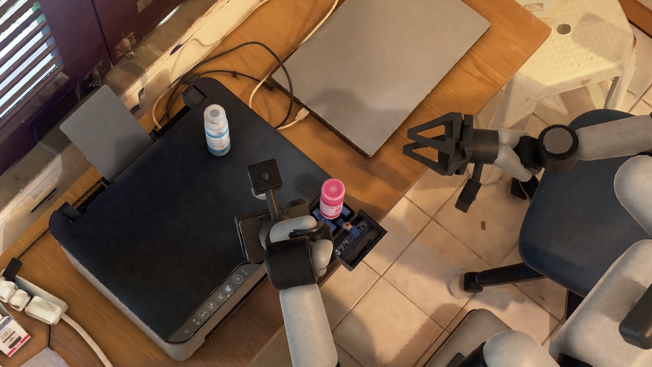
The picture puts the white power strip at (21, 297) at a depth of 181 centimetres.
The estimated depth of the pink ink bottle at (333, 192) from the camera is 170 centimetres.
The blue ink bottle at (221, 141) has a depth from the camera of 171 centimetres.
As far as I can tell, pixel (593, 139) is 169 centimetres from the camera.
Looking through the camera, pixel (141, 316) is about 167 centimetres away.
